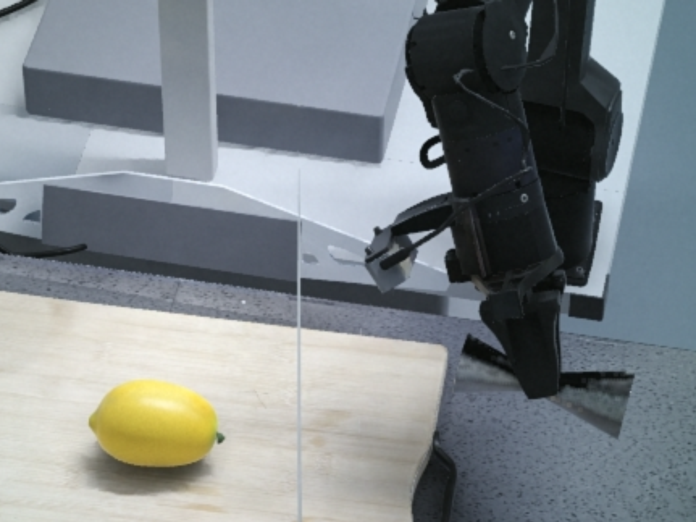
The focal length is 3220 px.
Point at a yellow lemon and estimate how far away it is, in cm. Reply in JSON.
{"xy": [150, 409], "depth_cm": 218.2}
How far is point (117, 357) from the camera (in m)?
2.30
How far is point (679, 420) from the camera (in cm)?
227.7
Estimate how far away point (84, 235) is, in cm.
256.8
